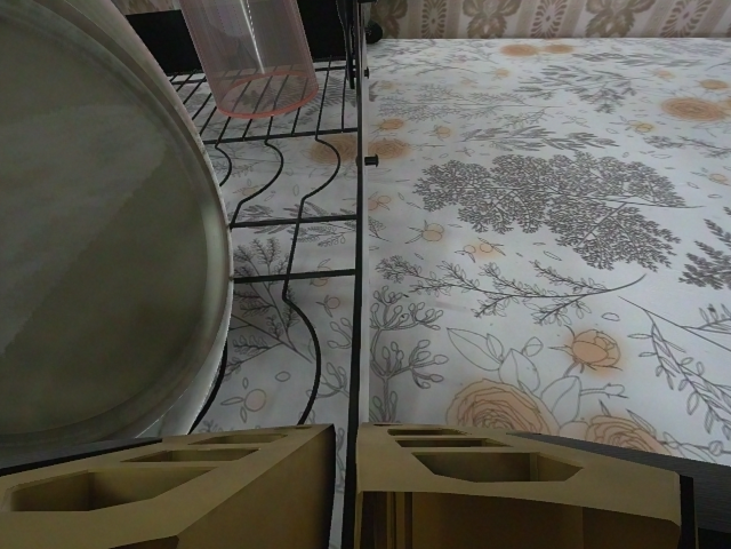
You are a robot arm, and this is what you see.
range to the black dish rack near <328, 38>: 28.8 cm.
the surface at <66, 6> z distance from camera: 4.5 cm.
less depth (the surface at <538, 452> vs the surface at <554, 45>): The surface at <538, 452>.
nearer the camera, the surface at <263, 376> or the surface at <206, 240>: The surface at <206, 240>.
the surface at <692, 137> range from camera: 21.0 cm.
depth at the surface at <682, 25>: 34.2 cm.
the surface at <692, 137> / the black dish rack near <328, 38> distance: 30.9 cm.
